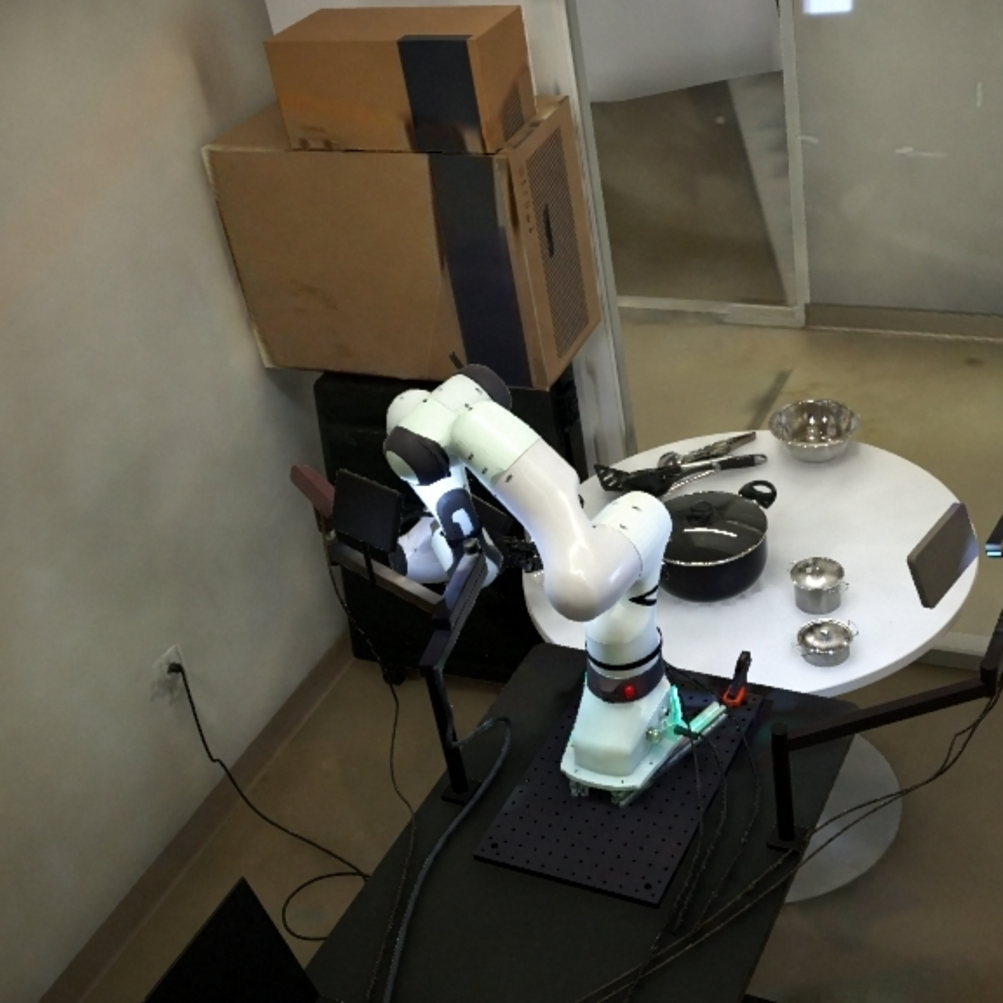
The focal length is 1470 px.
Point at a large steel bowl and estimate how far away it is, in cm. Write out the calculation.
Pixel: (817, 443)
Edges: (770, 430), (856, 430)
Size in the image = 856 − 770 = 86 px
Actual size ≈ 18.5 cm
Depth = focal length × actual size / size in the image = 1470 × 18.5 / 86 = 316.2 cm
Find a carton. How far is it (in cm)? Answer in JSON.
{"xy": [507, 228], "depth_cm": 298.4}
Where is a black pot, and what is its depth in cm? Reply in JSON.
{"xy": [674, 577], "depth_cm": 278.6}
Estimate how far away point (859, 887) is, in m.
3.130
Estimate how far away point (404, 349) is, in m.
3.267
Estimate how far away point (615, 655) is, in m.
2.218
